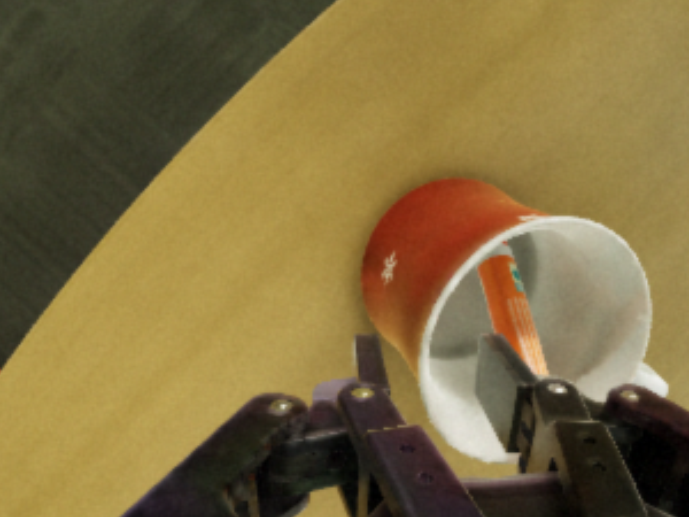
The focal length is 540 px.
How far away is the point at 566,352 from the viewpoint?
21.6 cm

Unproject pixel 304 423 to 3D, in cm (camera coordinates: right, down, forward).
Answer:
(-0.9, 3.5, 11.1)

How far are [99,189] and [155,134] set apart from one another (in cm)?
14.5

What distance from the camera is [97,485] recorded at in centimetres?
25.8

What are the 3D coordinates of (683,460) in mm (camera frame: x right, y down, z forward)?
(76, 43, 98)

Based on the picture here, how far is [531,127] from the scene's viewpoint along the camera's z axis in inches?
9.75

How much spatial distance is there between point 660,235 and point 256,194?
0.23 meters

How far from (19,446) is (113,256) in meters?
0.13

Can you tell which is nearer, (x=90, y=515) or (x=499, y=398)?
(x=499, y=398)

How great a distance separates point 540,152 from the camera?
0.827ft

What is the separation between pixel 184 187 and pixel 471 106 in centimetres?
13.4

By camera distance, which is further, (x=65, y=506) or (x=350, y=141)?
(x=65, y=506)

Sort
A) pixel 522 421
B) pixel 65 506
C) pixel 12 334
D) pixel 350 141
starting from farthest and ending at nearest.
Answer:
pixel 12 334, pixel 65 506, pixel 350 141, pixel 522 421

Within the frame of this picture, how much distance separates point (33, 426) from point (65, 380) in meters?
0.04

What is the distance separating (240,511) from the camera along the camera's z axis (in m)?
0.10

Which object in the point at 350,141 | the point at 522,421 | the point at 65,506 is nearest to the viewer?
the point at 522,421

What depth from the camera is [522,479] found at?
92 mm

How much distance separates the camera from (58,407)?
24.2 centimetres

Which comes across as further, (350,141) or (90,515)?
(90,515)

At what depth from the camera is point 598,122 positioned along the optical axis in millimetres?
253

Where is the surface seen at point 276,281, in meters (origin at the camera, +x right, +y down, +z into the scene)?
(-0.031, 0.010, 0.246)

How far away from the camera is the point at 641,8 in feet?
0.79
